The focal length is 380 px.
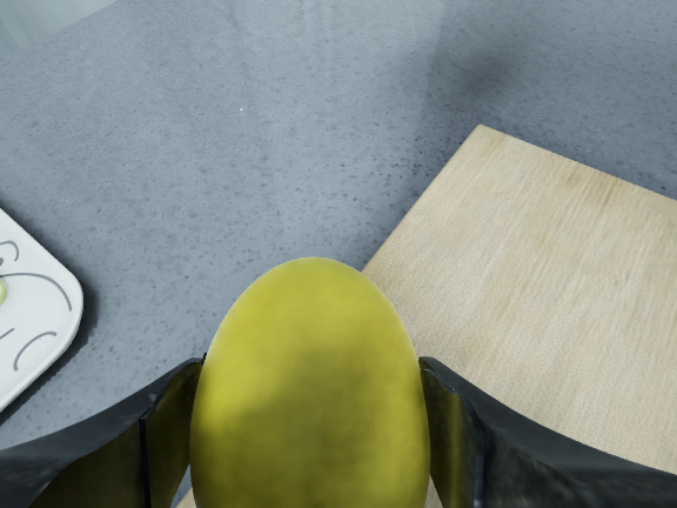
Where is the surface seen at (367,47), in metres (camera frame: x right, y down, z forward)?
(0.023, -0.175, 0.324)

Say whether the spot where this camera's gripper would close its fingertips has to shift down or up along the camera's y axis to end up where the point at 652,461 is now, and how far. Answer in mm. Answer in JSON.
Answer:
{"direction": "down", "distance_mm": 39}

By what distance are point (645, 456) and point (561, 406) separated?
0.101ft

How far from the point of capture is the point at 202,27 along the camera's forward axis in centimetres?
34.2

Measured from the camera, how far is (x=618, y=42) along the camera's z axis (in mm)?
325

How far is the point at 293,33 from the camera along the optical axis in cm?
33.6

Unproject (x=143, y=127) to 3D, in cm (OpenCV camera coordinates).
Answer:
(-14.6, -9.4, 27.1)

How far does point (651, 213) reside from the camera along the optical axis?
8.39 inches

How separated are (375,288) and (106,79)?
32.3 cm

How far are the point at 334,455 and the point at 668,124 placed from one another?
1.068 feet

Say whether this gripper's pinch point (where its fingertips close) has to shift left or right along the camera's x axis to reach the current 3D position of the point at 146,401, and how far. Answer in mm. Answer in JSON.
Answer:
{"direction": "left", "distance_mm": 33}

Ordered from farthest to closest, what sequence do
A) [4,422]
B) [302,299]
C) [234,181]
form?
[234,181]
[4,422]
[302,299]

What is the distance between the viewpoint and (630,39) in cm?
32.8

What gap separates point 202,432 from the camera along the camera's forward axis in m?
0.082

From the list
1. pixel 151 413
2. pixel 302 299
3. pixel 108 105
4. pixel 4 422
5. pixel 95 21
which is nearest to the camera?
pixel 151 413

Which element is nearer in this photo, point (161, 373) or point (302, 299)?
point (302, 299)

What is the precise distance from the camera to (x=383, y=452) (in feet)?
0.254

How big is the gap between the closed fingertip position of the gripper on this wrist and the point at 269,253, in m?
0.115

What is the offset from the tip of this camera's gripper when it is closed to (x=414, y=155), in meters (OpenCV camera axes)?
(0.058, -0.104, 0.145)

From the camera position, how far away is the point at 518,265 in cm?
19.5

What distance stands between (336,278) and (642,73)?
33.7 centimetres

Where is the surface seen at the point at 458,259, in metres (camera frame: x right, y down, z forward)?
(0.060, 0.003, 0.196)

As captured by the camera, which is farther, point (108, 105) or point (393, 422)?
point (108, 105)

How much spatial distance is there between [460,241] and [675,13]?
33.2 centimetres

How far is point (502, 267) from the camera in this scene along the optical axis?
0.194 m

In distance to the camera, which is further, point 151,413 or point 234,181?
point 234,181

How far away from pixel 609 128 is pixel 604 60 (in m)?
0.081
